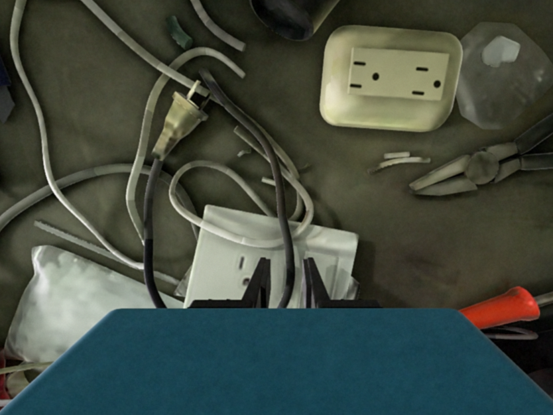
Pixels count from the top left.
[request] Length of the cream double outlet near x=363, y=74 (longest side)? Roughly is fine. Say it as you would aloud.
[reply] Nine centimetres.
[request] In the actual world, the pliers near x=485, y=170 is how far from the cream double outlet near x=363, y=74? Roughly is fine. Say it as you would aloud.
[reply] Twelve centimetres.
